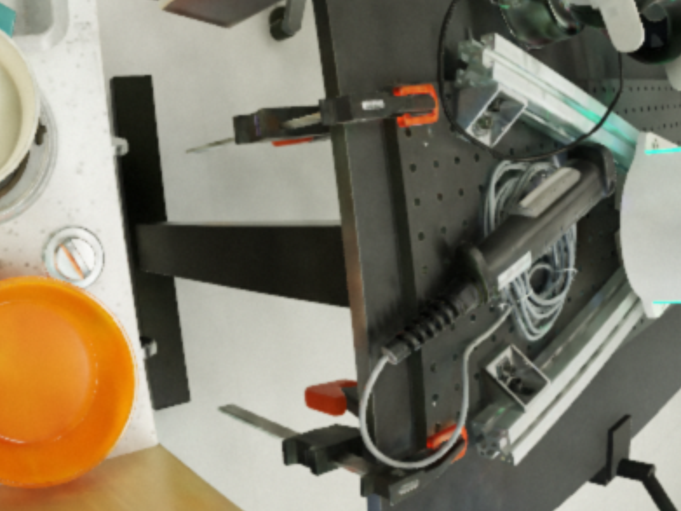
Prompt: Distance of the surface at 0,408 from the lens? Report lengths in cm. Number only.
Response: 42.0

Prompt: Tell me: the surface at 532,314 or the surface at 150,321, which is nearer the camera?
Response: surface at 532,314

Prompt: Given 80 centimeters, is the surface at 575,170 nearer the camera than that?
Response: yes

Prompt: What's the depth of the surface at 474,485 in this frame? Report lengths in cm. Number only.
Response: 53.3

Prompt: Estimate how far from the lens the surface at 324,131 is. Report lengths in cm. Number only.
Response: 47.3

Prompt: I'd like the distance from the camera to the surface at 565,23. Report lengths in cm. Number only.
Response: 51.6

